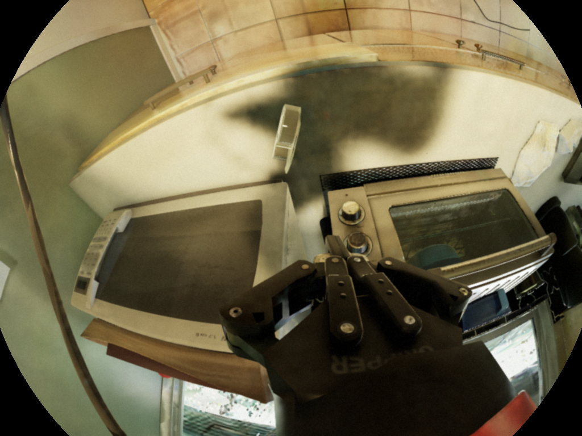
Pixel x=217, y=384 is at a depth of 0.216 m.
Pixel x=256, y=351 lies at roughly 0.070 m from the camera.
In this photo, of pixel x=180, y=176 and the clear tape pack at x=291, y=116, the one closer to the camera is the clear tape pack at x=291, y=116.
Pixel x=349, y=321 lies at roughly 0.068 m from the camera.
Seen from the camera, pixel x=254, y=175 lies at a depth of 0.401 m.
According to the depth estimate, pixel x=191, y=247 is 0.315 m from the camera.
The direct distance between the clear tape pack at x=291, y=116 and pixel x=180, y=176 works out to 0.272 m.
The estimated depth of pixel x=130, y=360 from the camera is 0.289 m.
